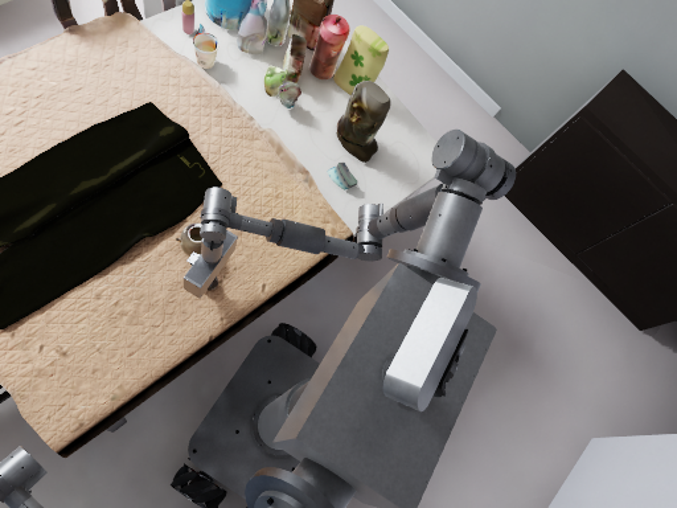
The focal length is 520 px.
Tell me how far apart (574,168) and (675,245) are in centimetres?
51.0

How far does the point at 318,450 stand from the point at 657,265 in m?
2.16

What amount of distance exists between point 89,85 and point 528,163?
1863 mm

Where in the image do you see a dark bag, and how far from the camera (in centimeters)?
(366, 109), 142.1 centimeters

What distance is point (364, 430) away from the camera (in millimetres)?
674

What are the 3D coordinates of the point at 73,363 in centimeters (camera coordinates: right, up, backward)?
(-60.4, -24.9, -117.7)

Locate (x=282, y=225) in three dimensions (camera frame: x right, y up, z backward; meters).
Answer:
(-0.117, 0.059, -1.076)

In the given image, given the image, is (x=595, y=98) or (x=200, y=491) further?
(x=595, y=98)

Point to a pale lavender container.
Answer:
[253,27]

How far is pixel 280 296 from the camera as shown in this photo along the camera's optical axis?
139.2 centimetres

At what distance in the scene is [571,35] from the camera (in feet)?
7.50

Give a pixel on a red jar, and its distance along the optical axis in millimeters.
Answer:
(335,25), 1489 millimeters

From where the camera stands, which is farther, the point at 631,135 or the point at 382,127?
the point at 631,135

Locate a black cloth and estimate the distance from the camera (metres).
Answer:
(83, 236), 1.282 metres

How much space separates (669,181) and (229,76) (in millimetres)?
1714

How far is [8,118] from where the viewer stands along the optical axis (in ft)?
4.40

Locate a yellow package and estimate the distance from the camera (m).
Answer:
(362, 41), 1.490 m

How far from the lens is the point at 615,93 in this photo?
2.13 meters

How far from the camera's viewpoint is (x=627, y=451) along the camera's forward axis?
203.6 centimetres

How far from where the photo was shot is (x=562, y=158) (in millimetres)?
2269

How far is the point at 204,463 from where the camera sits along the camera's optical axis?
1.61 m

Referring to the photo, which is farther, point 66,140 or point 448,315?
point 66,140
